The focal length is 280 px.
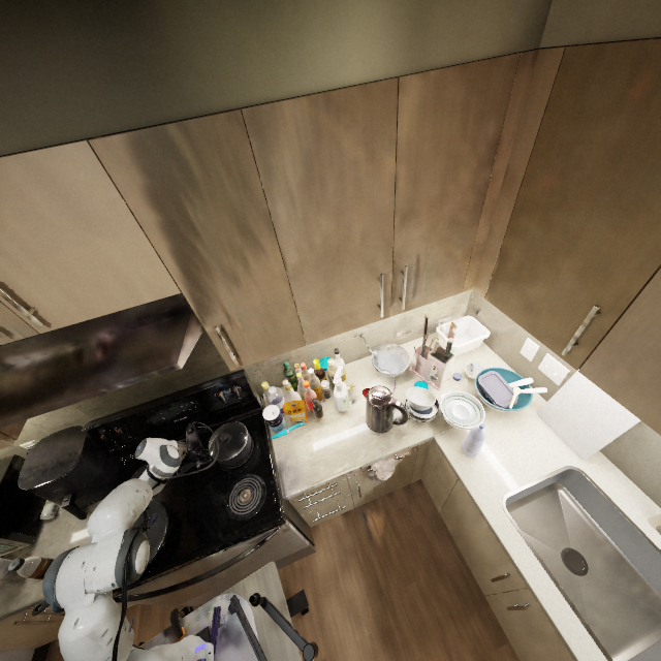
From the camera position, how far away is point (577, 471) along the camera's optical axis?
1211 mm

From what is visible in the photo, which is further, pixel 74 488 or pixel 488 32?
pixel 74 488

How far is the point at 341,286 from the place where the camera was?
1007 mm

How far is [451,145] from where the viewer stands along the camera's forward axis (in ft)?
2.66

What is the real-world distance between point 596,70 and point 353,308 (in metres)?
0.85

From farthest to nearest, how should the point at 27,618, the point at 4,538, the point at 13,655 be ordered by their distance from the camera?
the point at 13,655, the point at 27,618, the point at 4,538

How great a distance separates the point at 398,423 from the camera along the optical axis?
1.41 m

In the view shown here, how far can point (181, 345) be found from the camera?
0.83 meters

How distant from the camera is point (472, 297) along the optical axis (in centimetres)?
173.6

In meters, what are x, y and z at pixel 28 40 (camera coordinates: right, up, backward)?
(-0.510, 0.489, -0.474)

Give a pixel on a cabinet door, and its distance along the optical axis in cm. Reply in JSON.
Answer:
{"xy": [246, 313], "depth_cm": 94.8}

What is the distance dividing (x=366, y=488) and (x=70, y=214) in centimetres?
177.4

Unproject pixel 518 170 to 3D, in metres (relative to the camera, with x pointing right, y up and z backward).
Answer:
(0.590, 0.500, -0.879)

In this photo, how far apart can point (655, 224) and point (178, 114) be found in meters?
1.06

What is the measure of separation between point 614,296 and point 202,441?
174.1cm

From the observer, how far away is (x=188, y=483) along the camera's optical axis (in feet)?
4.39

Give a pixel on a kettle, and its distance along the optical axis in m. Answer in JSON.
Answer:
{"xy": [385, 419], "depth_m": 1.355}

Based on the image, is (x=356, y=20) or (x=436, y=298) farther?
(x=436, y=298)

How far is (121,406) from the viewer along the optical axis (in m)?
1.41
